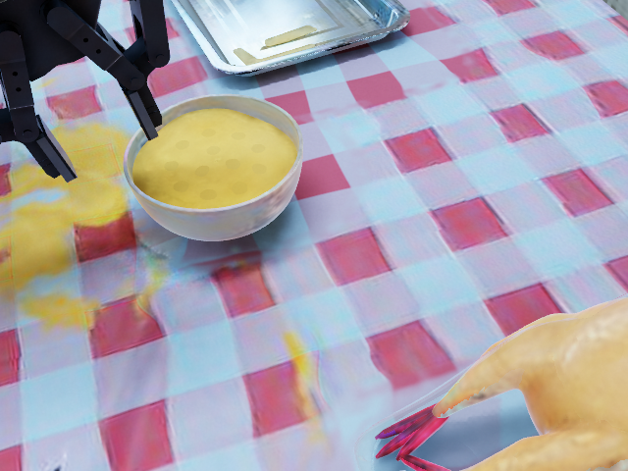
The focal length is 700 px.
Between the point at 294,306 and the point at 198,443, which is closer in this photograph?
the point at 198,443

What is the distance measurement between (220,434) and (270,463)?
0.032 metres

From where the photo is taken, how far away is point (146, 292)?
1.448ft

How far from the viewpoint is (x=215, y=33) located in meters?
0.645

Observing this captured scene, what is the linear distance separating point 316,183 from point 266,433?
19.6 cm

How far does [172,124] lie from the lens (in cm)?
48.4

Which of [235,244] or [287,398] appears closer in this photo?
[287,398]

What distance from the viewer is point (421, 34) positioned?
630mm

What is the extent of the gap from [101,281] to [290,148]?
150 mm

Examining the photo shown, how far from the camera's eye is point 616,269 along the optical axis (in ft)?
1.434

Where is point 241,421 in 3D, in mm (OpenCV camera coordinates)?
(-39, 101, 378)

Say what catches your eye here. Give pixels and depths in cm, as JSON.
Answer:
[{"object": "beige bowl", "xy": [197, 227], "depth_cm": 42.2}]

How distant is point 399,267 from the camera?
1.464ft

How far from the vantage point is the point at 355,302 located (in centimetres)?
42.9

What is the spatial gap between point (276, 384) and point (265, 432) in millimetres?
29

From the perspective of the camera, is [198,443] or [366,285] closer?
[198,443]

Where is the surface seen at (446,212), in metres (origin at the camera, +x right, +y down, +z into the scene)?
(0.091, -0.016, 0.477)

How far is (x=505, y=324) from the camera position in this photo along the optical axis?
413mm
